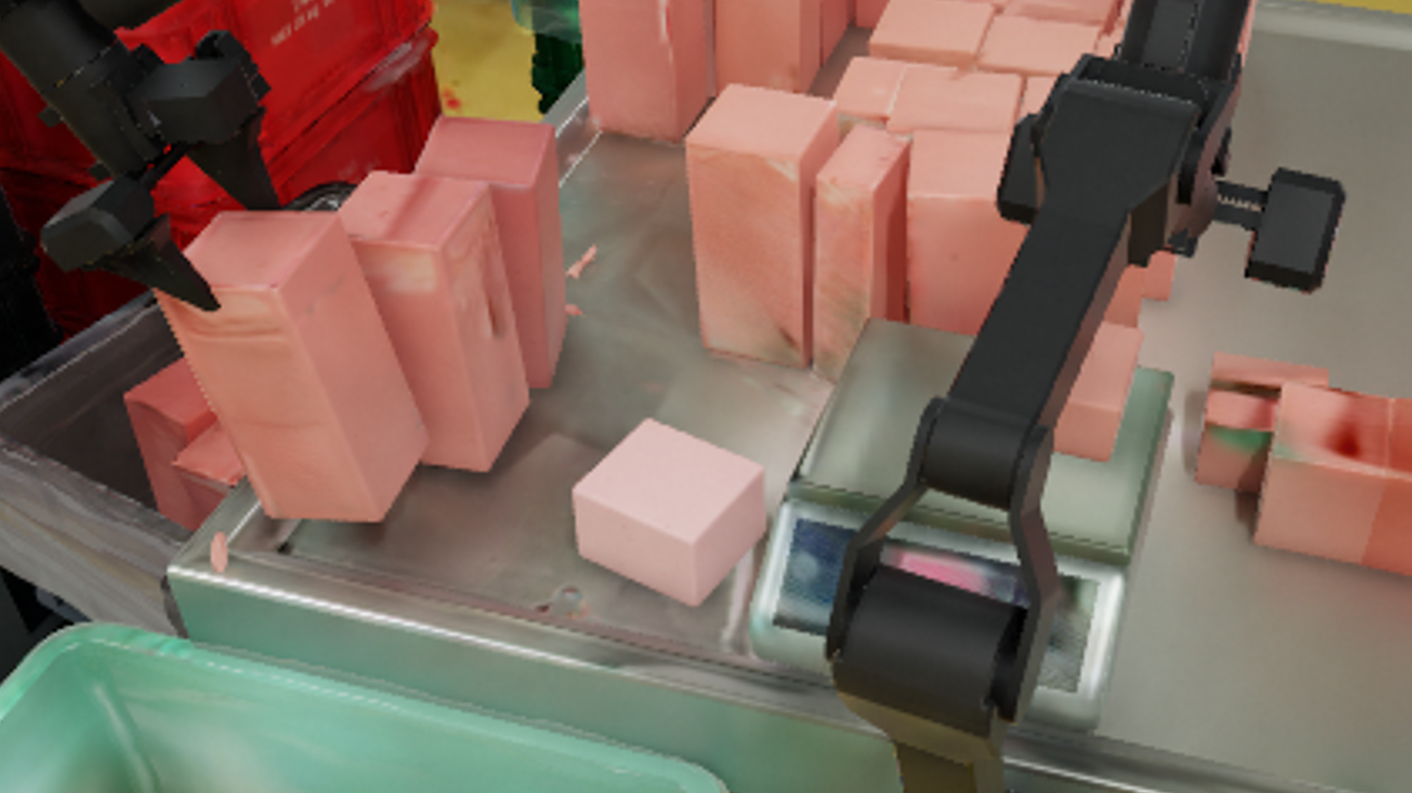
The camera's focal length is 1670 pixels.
- the pink block seen at (336, 406) range from camera: 1.084 meters
- the pink block seen at (336, 406) maximum length: 0.229 meters
- the pink block seen at (336, 406) real width: 0.123 meters
